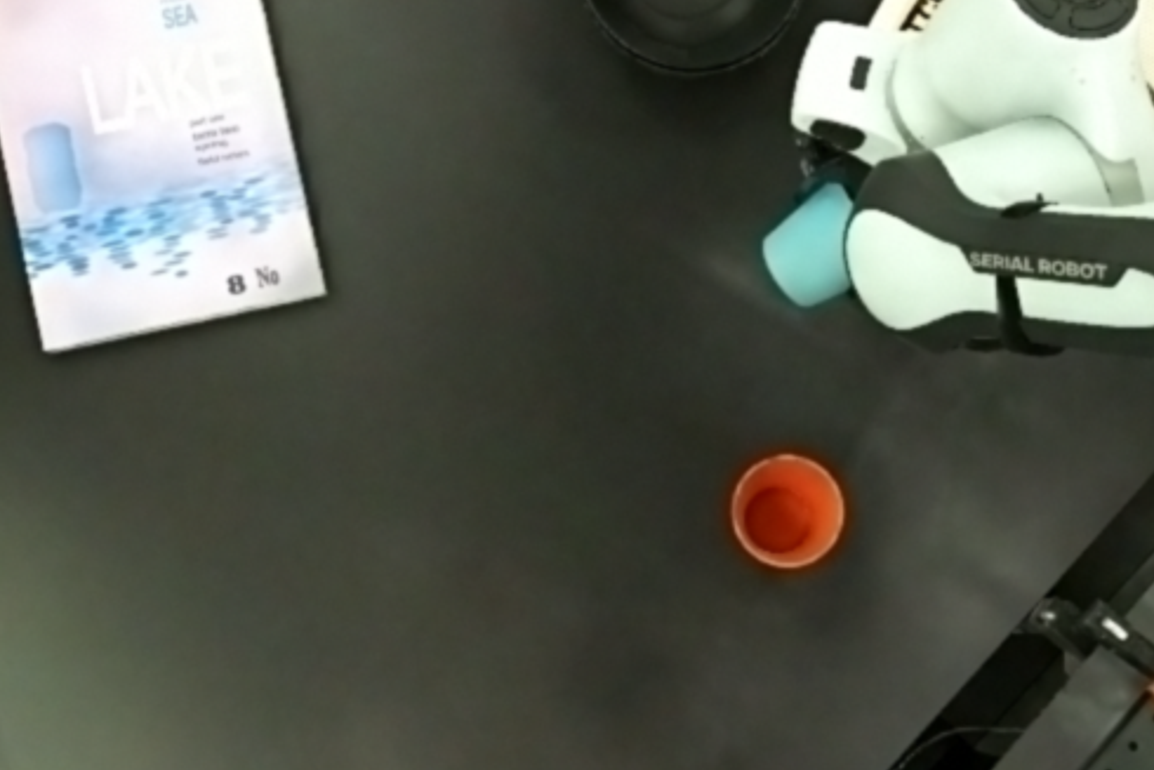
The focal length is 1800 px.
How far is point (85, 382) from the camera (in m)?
1.33
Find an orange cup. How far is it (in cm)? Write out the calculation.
Pixel: (790, 519)
Edges: (787, 455), (787, 567)
Apparent size = 567 - 455 = 112 px
Physical size ≈ 7.9 cm
Depth = focal length × physical size / apparent size = 1800 × 7.9 / 112 = 127.0 cm
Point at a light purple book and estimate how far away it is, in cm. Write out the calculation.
Pixel: (184, 116)
Edges: (7, 171), (287, 112)
Apparent size = √((287 - 7)² + (171 - 112)²) = 286 px
Physical size ≈ 21.3 cm
Depth = focal length × physical size / apparent size = 1800 × 21.3 / 286 = 134.1 cm
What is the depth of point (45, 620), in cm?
130.8
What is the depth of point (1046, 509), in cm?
133.8
